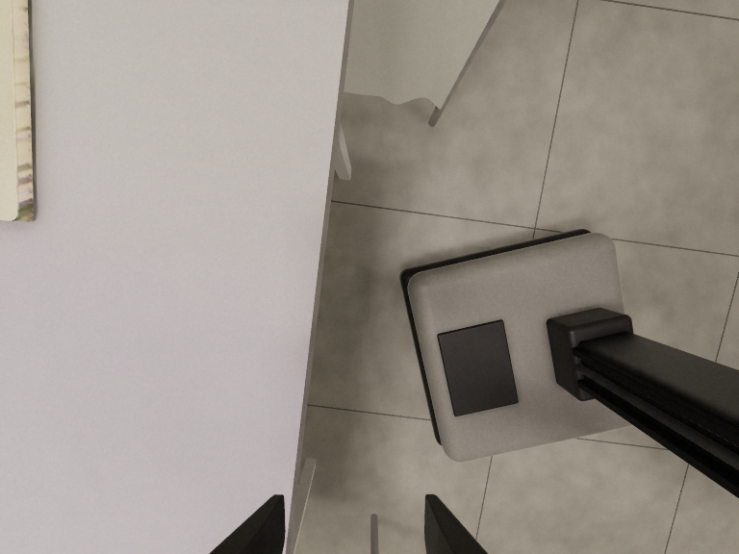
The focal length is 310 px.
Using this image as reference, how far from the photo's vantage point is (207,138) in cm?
14.3

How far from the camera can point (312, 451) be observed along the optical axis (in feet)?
3.13

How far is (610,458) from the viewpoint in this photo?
0.96 meters

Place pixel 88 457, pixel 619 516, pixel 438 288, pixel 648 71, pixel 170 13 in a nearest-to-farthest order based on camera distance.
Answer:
pixel 170 13 < pixel 88 457 < pixel 438 288 < pixel 648 71 < pixel 619 516

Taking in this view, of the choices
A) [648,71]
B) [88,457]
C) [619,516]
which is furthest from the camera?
[619,516]

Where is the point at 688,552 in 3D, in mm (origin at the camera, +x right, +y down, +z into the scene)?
(1008, 871, 995)

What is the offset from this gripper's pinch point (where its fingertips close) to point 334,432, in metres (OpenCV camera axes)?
(-0.101, 0.399, 0.856)

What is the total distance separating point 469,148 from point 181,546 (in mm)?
925

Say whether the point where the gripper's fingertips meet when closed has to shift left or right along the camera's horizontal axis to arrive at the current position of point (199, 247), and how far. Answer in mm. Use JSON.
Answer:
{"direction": "left", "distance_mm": 76}

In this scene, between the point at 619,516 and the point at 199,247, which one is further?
the point at 619,516

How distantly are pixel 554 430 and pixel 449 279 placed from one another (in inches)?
17.04

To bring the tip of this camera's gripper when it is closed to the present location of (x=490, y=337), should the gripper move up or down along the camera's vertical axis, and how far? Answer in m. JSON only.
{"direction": "down", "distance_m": 0.064}

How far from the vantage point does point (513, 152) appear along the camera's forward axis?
85.8cm

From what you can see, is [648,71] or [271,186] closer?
[271,186]

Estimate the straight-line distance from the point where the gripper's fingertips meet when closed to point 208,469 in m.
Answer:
0.11

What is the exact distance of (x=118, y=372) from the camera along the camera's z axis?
0.15 metres

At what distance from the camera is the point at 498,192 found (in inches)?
34.23

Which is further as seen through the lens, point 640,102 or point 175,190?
point 640,102

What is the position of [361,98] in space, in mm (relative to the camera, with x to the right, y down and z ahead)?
(-22, -477, 841)

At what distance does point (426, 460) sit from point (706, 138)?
3.923 ft

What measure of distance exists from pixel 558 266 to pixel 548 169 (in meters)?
0.33

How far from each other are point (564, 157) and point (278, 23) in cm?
94.6

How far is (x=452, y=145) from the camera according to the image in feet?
2.81

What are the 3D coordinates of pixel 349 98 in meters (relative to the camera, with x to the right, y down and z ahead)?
(-0.053, -0.477, 0.841)

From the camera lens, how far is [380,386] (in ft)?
3.06

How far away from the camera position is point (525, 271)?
687 mm

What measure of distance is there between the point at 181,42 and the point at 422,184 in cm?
77.8
